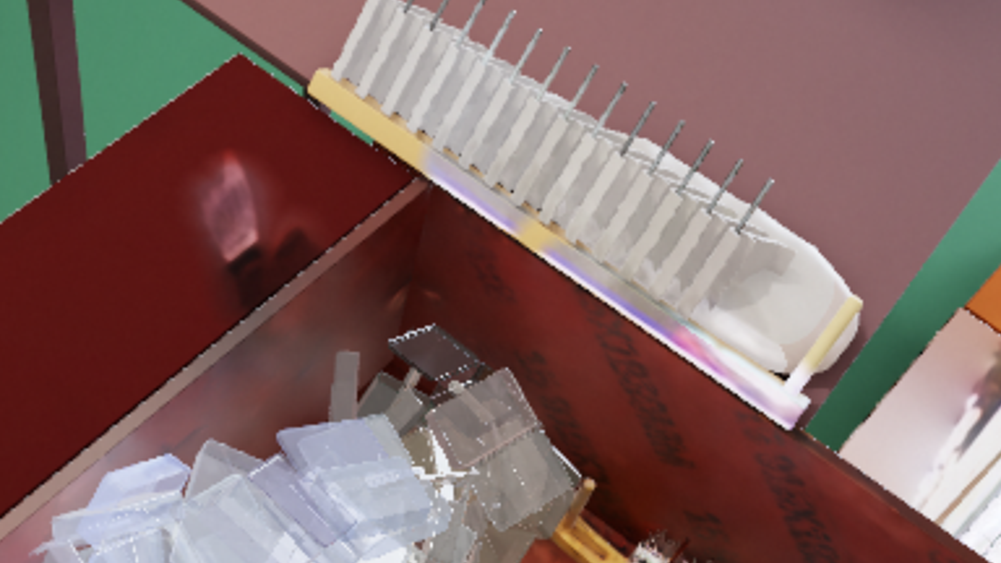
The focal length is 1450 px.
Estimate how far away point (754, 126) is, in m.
1.335
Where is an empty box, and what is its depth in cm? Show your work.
Pixel: (230, 509)
Opposite edges: (235, 479), (311, 562)
Apparent size = √((311 − 235)² + (562 − 479)²) = 113 px
Actual size ≈ 8.7 cm
Depth = focal length × actual size / apparent size = 1450 × 8.7 / 113 = 111.6 cm
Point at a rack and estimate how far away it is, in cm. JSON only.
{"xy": [483, 199], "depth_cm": 122.3}
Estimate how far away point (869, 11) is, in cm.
143.6
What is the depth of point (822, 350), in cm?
114.0
